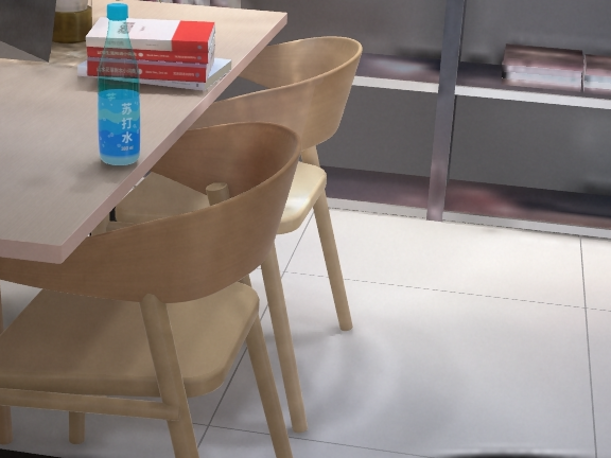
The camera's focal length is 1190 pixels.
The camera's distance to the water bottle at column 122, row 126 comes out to 1.7 m.
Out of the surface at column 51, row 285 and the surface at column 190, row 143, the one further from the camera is the surface at column 190, row 143.
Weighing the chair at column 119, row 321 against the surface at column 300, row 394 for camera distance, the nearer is the chair at column 119, row 321.
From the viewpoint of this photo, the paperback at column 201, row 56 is 2.1 m away.
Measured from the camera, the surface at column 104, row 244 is 1.6 m away.
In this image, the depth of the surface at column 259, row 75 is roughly 2.7 m.
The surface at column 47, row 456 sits 2.3 m from the camera.
